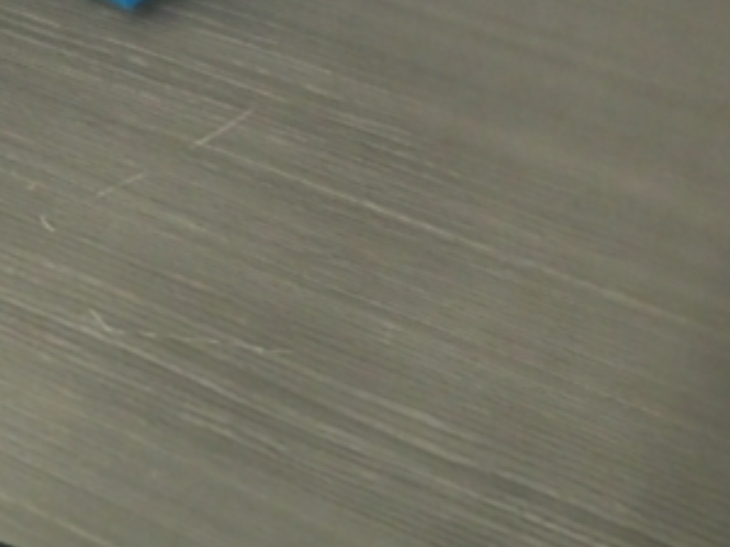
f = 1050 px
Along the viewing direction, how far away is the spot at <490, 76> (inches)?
17.0
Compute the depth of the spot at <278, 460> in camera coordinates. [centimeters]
36.1
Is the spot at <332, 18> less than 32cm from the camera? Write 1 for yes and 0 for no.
0
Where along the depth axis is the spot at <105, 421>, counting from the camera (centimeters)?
36.3
